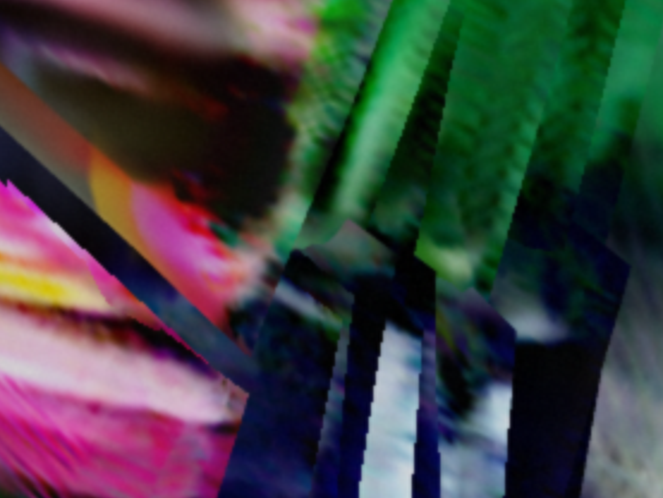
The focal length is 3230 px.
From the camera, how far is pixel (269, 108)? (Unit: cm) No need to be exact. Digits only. 35
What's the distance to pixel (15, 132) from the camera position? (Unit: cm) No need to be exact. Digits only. 39
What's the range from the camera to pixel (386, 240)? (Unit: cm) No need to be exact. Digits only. 37
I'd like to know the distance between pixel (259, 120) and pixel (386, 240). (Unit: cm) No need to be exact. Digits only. 3
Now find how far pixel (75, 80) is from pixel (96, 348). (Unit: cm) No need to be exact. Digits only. 3
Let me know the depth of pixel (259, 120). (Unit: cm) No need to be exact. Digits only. 35
